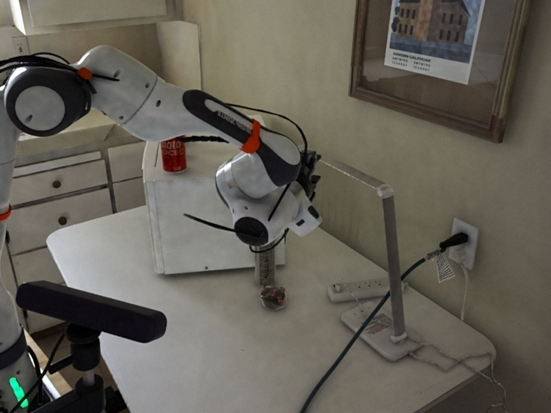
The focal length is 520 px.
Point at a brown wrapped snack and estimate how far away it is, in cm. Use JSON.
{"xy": [270, 294], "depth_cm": 136.5}
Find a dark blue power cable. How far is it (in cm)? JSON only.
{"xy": [334, 365], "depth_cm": 114.4}
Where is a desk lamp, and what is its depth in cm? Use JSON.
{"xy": [391, 344], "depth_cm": 121.8}
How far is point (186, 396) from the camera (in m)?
1.113
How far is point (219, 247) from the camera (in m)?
1.486
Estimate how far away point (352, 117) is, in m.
1.502
